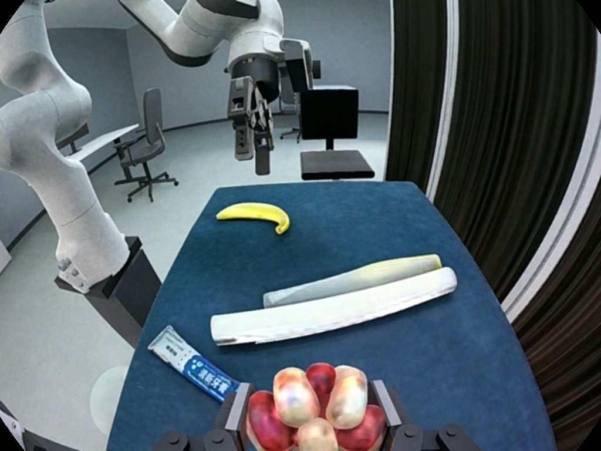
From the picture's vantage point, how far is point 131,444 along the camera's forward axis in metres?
0.168

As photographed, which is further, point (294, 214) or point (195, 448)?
point (294, 214)

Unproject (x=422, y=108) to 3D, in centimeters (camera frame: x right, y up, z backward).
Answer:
(47.7, 45.8, -80.4)

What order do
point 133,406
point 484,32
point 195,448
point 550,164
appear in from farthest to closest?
point 484,32, point 550,164, point 133,406, point 195,448

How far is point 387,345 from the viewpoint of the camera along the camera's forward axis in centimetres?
29.7

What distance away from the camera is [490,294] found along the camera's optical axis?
335 millimetres

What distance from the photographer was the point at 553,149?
0.284 meters

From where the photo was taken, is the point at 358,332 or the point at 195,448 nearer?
the point at 195,448

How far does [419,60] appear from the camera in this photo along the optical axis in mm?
736

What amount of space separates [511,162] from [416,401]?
21.80 inches

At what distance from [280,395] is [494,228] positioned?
0.676 m

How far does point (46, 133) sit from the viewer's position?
217 millimetres

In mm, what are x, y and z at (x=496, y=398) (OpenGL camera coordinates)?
(263, -232, -194)

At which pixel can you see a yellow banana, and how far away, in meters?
(250, 207), 0.541 meters

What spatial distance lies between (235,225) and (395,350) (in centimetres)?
41.2

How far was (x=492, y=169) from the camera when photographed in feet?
1.634

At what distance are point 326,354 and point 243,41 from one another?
456 mm

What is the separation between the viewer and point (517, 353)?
235 mm
